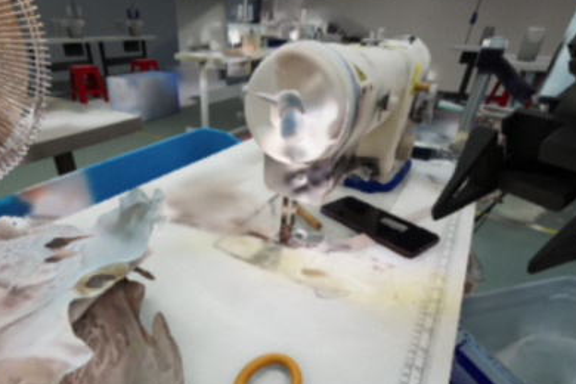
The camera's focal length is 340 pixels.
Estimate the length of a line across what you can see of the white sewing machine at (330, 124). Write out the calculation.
True span ≈ 27.2 cm
Opposite edges: (284, 274), (356, 42)
Apparent span = √((356 − 284)² + (274 − 42)²) = 243 px
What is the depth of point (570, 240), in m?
0.214
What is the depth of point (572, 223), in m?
0.214
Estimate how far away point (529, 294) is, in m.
1.050
